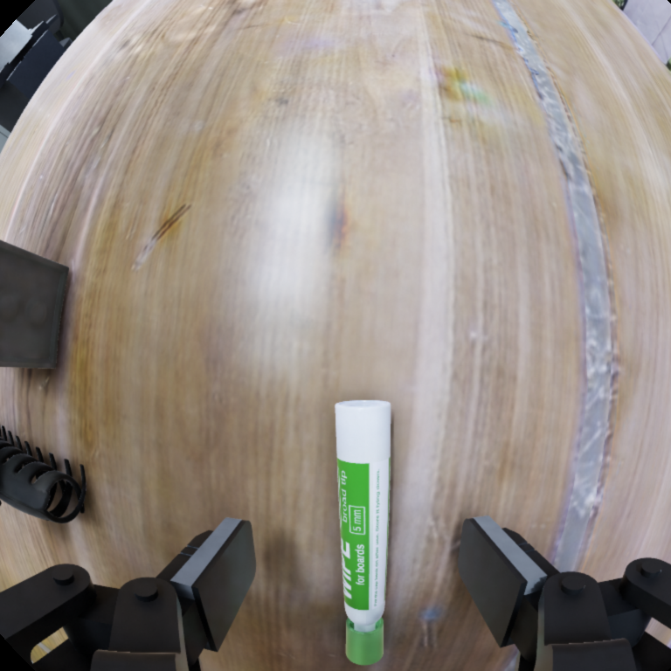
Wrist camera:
For a straight-on approach to the green cylinder, what lateral and vertical repositioning does the gripper need first (centimetres)?
=> Shift 0.2 centimeters right and 6.1 centimeters down.
What's the end-effector-frame vertical offset between the gripper's line and the spot at pixel x=485, y=642 (centimetres)?
=> About 9.3 centimeters down.
How far forward along the gripper's axis does the green cylinder sit relative to the gripper's fingertips (centimetres)?
=> Still 1.3 centimeters.
Aligning with the spot at pixel x=143, y=181. Lateral correction? Vertical correction (centimetres)?
=> Move the gripper 10.6 centimeters left and 14.5 centimeters up.
What would it take, sideways and vertically, for the arm to point at the spot at pixel x=556, y=439 (centimetres)?
=> Shift it 8.4 centimeters right and 2.3 centimeters up.
Determine if the end effector, advanced 4.7 centimeters along its pointing direction, would still be short of the spot at pixel x=485, y=642.
=> No.
